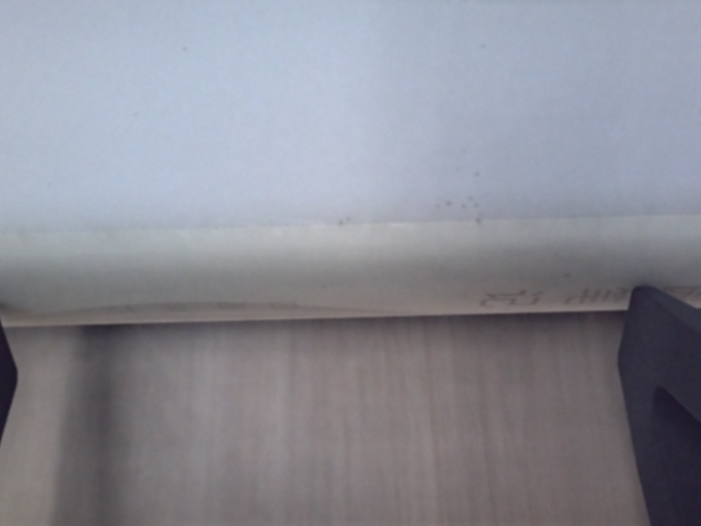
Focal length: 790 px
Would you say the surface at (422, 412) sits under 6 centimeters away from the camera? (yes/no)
no
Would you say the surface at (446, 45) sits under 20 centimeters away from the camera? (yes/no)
yes
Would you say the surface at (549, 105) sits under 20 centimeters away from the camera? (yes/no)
yes
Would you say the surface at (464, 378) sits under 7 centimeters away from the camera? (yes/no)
no
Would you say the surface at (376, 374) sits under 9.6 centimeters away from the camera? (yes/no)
no
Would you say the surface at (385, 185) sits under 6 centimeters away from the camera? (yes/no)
no
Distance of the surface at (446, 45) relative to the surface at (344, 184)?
2.3 centimeters
